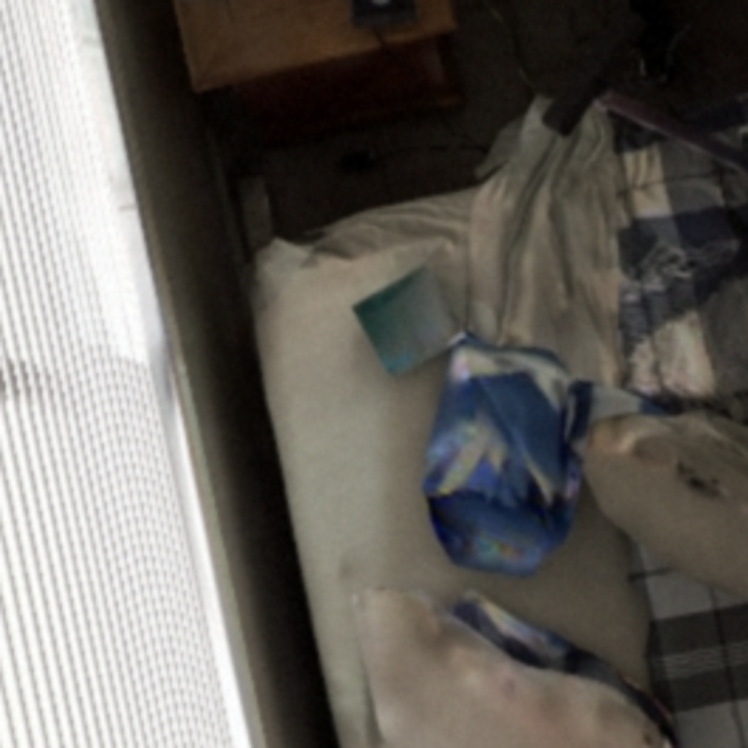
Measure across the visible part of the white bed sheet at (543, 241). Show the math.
Actual span ~ 20.9 cm
Opposite edges: (468, 246), (606, 238)
Span in pixels = sqrt((606 - 468)**2 + (246 - 238)**2) = 138 px
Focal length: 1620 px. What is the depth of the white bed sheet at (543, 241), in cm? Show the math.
Distance from the camera = focal length * actual span / span in pixels = 1620 * 20.9 / 138 = 245.3 cm
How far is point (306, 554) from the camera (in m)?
2.521
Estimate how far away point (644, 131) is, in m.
2.553
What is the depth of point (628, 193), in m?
2.463
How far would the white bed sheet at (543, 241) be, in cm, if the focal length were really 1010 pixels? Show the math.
Distance from the camera = focal length * actual span / span in pixels = 1010 * 20.9 / 138 = 153.0 cm
